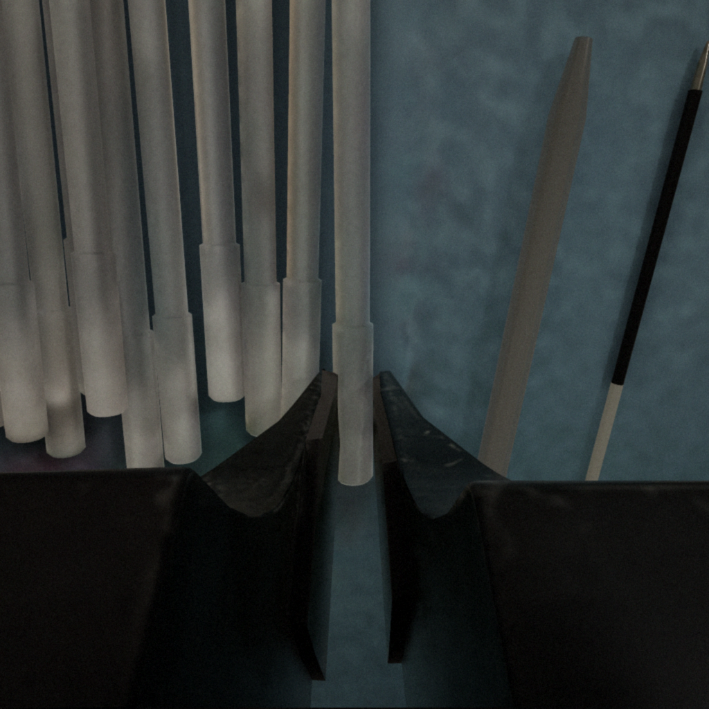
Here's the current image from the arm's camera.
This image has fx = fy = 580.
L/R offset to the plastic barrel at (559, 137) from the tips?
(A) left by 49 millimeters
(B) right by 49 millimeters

B

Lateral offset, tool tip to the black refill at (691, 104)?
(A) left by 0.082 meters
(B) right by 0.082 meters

B

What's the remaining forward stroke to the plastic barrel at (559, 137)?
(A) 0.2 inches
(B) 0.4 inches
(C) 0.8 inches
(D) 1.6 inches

D

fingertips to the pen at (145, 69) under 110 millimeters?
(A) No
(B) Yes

B

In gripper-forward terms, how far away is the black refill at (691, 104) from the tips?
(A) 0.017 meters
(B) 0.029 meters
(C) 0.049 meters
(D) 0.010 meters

C

